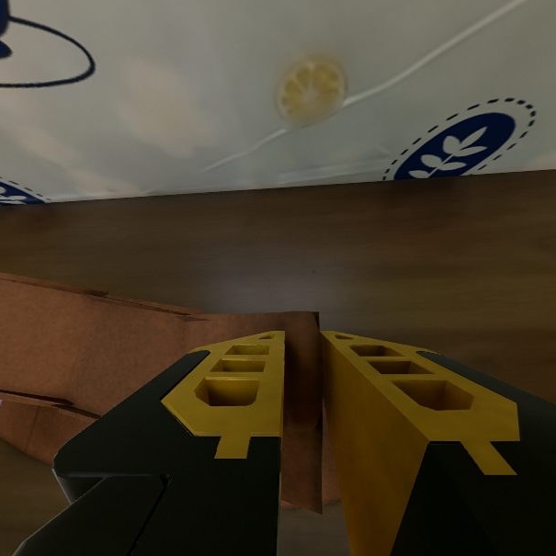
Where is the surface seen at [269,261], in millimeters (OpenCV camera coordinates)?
(-12, -23, 303)

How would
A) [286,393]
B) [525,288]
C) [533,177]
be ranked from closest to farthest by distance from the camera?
[286,393]
[525,288]
[533,177]

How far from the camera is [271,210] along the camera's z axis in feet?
1.07

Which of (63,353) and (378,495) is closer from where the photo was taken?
(378,495)

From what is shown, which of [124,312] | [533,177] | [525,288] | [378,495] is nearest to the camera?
[378,495]

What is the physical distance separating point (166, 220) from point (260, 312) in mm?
201

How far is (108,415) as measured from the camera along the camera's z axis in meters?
0.03

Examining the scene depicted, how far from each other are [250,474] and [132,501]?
0.01 m

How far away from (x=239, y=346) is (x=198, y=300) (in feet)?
0.81

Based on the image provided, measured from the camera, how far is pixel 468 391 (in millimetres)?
39

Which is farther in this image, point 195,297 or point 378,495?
point 195,297

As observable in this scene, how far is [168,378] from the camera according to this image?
44 mm

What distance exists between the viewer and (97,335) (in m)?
0.15

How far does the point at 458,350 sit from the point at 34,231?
2.011 feet

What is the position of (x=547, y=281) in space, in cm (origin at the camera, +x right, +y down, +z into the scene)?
(31.1, 0.4, 26.4)

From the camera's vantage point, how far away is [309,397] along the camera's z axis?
7.0 centimetres

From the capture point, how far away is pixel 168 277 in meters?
0.31

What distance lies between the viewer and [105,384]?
0.14 meters

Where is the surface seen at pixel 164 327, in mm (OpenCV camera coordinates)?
(-73, 31, 144)

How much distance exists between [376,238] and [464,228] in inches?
4.36

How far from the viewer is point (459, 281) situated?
273 millimetres

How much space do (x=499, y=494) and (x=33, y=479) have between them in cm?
42.9

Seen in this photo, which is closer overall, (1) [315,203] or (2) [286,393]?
(2) [286,393]
